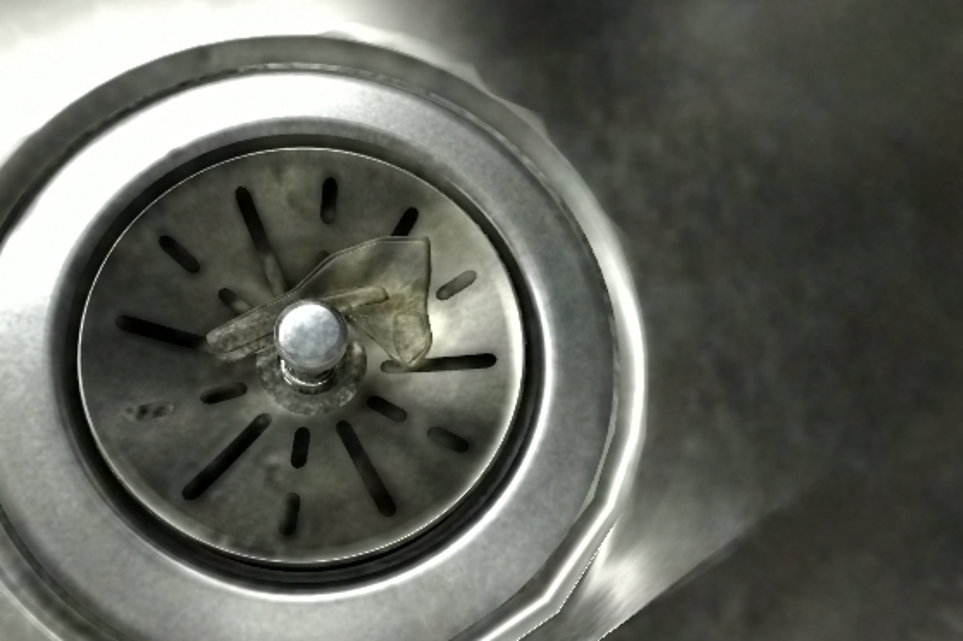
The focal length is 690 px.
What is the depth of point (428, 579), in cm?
11.7
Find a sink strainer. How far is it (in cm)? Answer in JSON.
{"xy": [352, 285], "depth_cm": 14.6}
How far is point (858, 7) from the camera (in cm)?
16.2
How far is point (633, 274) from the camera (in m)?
0.136
